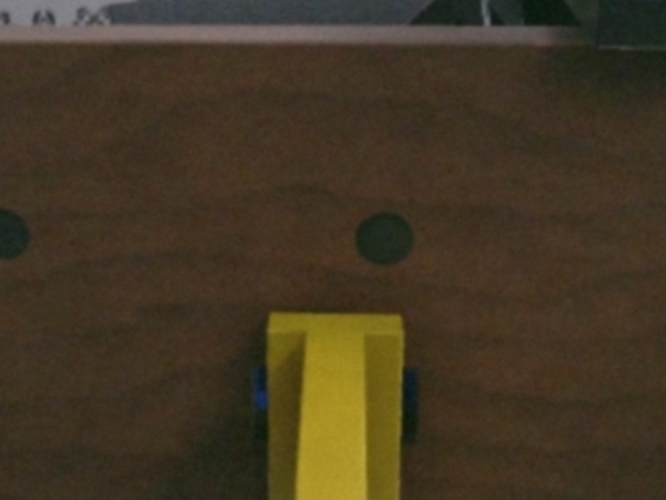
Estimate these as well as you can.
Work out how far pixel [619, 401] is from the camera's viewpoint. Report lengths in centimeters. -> 14.1
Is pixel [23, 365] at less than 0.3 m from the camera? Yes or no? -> Yes
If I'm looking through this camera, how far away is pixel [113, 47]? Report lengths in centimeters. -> 12.5
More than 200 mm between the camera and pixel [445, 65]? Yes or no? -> No
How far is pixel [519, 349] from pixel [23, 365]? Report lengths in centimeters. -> 5.3
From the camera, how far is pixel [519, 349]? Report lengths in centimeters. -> 13.9
